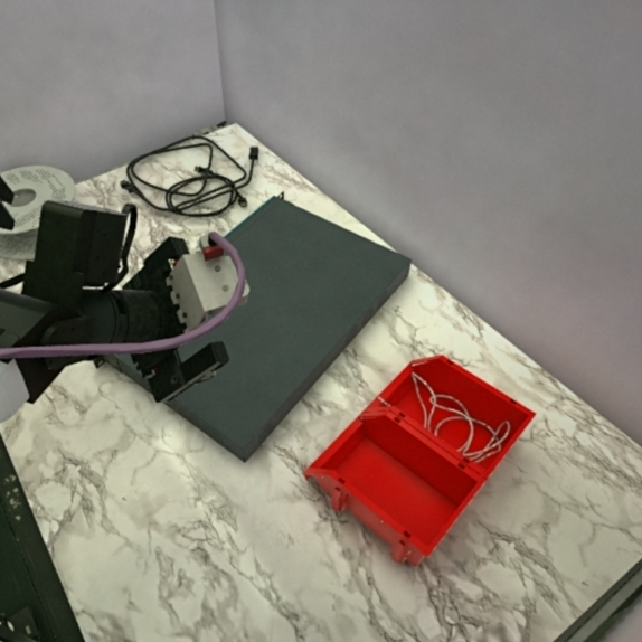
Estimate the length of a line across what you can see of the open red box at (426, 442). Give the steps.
True size ≈ 24.3 cm
Endpoints: (360, 521), (481, 379)
Size in the image = √((481 − 360)² + (521 − 379)²) = 187 px
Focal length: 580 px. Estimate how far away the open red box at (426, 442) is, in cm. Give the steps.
Distance = focal length × true size ÷ size in the image = 580 × 24.3 ÷ 187 = 75.4 cm
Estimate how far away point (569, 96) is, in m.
0.637
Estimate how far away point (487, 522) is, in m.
0.719
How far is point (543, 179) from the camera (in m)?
0.714
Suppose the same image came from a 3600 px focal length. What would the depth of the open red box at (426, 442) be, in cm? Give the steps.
Distance = focal length × true size ÷ size in the image = 3600 × 24.3 ÷ 187 = 467.8 cm
